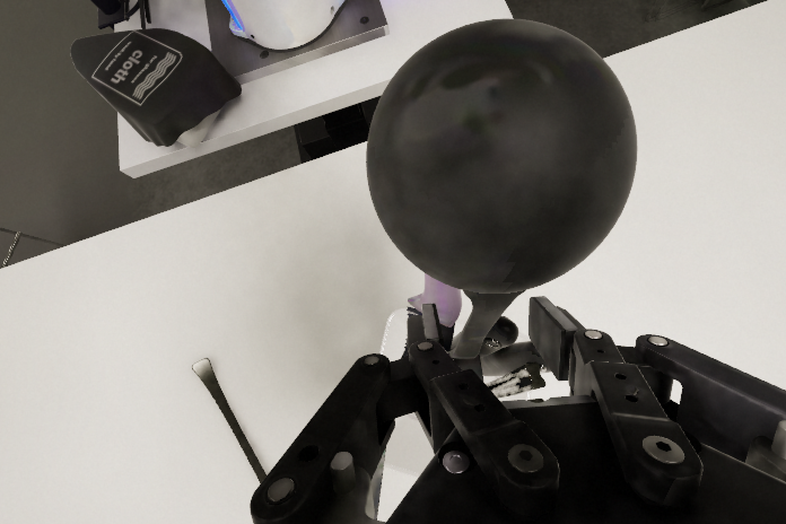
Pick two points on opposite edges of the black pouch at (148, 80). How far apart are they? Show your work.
Actual size ≈ 13.4 cm
Opposite edges: (118, 111), (191, 38)
Apparent size = √((191 − 118)² + (111 − 38)²) = 103 px
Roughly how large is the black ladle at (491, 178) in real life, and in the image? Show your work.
Actual size ≈ 8.1 cm
Opposite edges: (386, 87), (584, 259)
Apparent size = √((584 − 386)² + (259 − 87)²) = 262 px
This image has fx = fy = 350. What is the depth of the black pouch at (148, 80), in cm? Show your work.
Distance = focal length × actual size / apparent size = 350 × 13.4 / 103 = 45.5 cm
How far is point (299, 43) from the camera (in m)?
0.50
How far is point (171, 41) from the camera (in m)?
0.46
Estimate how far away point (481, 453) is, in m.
0.07
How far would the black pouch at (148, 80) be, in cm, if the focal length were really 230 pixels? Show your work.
Distance = focal length × actual size / apparent size = 230 × 13.4 / 103 = 29.9 cm
